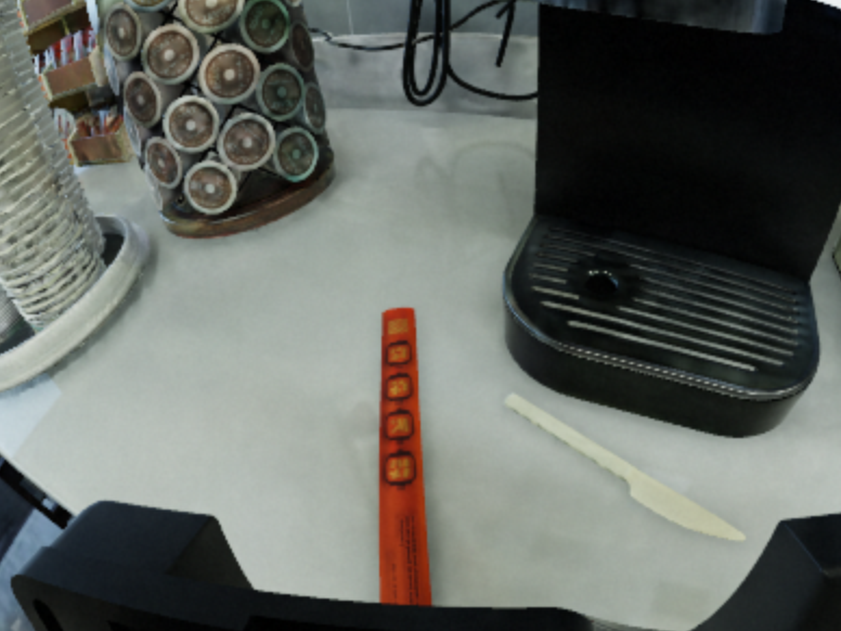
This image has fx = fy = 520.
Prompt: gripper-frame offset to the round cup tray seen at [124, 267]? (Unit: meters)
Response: Left by 0.305 m / up by 0.074 m / forward by 0.262 m

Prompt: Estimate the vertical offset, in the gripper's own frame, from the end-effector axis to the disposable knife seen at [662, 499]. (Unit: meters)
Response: Down by 0.020 m

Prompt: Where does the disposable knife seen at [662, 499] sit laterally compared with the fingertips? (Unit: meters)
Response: Right by 0.091 m

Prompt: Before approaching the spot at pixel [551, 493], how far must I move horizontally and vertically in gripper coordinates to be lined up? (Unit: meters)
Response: Right by 0.035 m / down by 0.021 m

